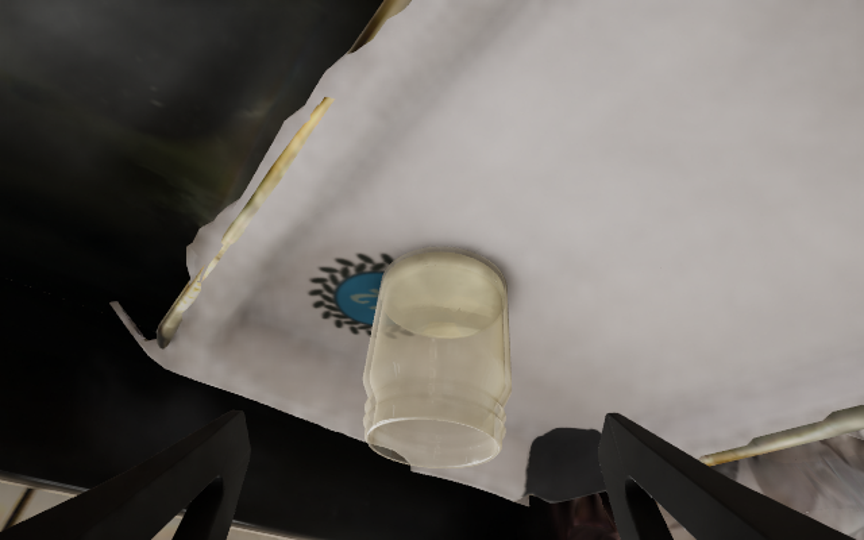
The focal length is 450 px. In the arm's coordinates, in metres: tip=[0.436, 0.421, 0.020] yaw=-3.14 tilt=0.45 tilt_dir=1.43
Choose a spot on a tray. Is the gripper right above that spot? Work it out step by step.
Tray: pixel (258, 199)
Spot straight below the gripper: (444, 186)
Gap right in the image ≈ -0.059 m
Gap up in the image ≈ 0.015 m (as if seen from straight overhead; perspective puts the point's pixel below the landing spot)
Image right, in the arm's axes = (cos(yaw), sin(yaw)) = (cos(-3.14), sin(-3.14)) = (-1.000, -0.002)
Image up, in the arm's axes = (-sin(yaw), cos(yaw)) = (0.002, -1.000)
Move = gap right · image right + gap up · image up = -0.059 · (-1.000, -0.002) + 0.015 · (0.002, -1.000) = (0.059, -0.015) m
Target = tip + move = (0.436, 0.421) + (0.059, -0.015) = (0.495, 0.406) m
Length of the move = √(0.059² + (-0.015)²) = 0.061 m
Lined up (within 0.02 m)? 0.061 ≥ 0.02, so no
